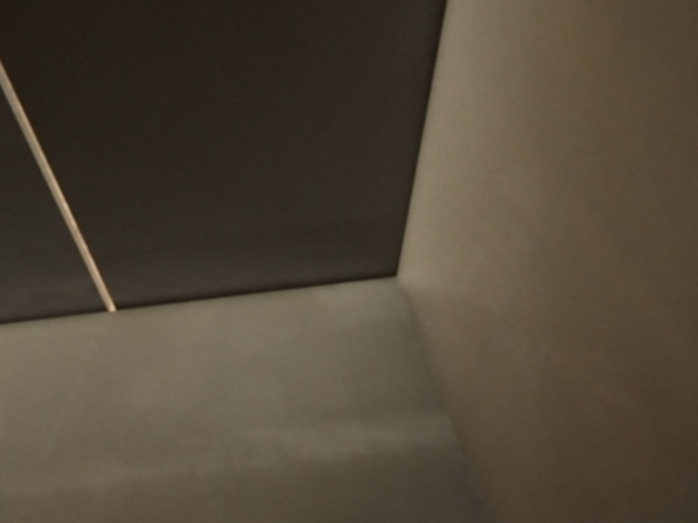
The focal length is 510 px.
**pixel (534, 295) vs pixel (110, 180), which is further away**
Pixel (110, 180)

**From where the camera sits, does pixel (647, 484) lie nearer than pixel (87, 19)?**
Yes

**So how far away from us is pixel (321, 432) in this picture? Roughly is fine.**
0.59 meters

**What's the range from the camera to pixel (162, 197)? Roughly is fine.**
0.57 meters

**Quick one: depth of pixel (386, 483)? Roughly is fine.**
0.55 meters

